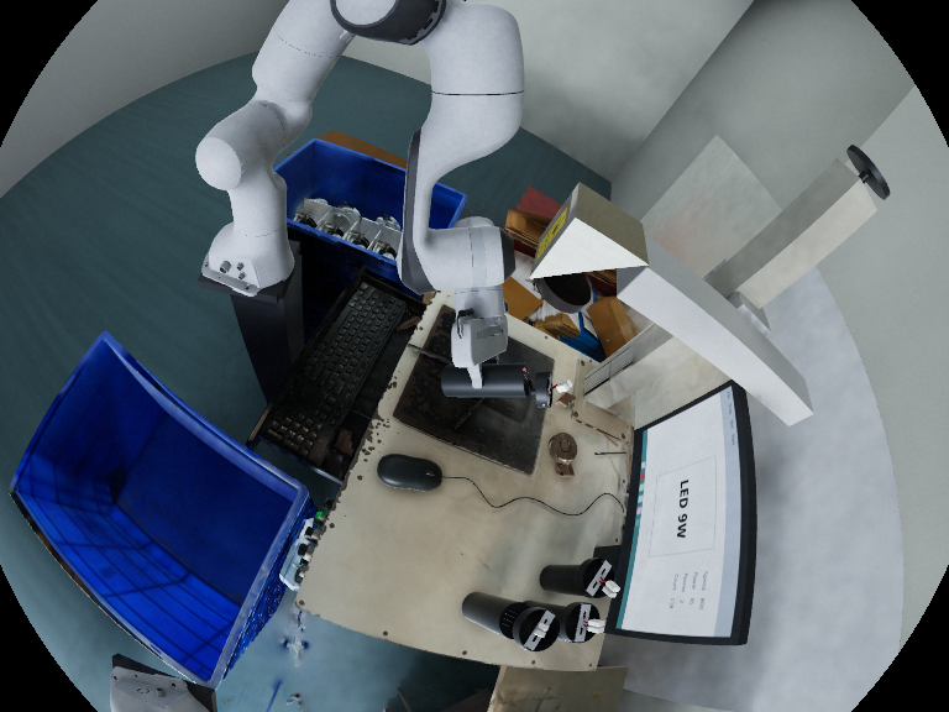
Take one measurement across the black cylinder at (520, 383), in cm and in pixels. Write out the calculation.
Actual size ≈ 23.3 cm
Endpoints: (441, 374), (568, 389)
Size in the image = √((568 − 441)² + (389 − 374)²) = 128 px
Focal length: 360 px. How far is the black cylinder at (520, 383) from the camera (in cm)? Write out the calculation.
Depth = focal length × actual size / size in the image = 360 × 23.3 / 128 = 65.5 cm
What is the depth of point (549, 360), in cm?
88.7
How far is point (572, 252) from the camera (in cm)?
41.0
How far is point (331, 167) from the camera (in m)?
1.114
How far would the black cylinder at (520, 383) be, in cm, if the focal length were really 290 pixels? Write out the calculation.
Depth = focal length × actual size / size in the image = 290 × 23.3 / 128 = 52.8 cm
